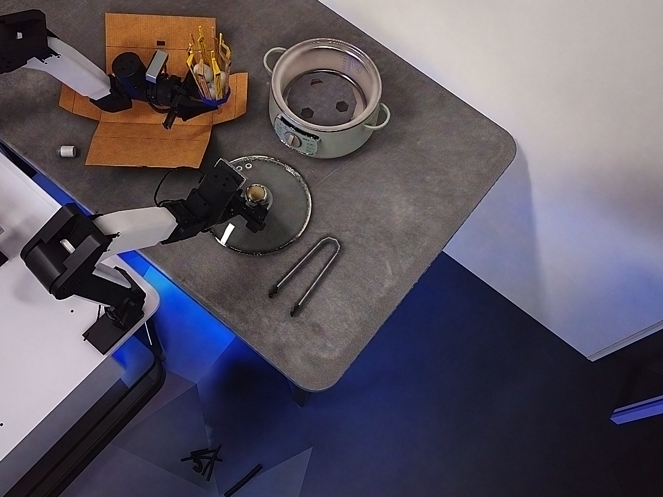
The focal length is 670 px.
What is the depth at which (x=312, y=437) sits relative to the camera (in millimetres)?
2024

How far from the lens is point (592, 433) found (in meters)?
2.091

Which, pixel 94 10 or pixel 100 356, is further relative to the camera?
pixel 94 10

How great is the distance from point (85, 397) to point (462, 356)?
1.136 m

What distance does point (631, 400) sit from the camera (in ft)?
7.017

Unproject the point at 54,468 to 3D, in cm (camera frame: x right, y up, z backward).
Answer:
(-74.9, -59.5, -181.0)

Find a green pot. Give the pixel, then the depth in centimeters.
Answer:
(361, 64), 147.7 centimeters

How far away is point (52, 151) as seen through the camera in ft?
4.852

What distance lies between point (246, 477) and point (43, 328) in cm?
86.9

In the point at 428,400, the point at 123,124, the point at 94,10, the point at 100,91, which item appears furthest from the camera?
the point at 428,400

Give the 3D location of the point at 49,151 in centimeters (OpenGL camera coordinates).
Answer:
(-62.3, 21.4, -147.8)

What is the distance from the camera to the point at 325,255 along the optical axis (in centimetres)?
143.7

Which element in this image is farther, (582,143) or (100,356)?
(582,143)

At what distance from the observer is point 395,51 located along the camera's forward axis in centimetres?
163.7

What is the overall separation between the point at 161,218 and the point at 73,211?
17.2 cm

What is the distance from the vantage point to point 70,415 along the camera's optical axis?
5.779 ft

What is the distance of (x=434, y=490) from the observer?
1.995 meters

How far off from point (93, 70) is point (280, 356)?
697 mm
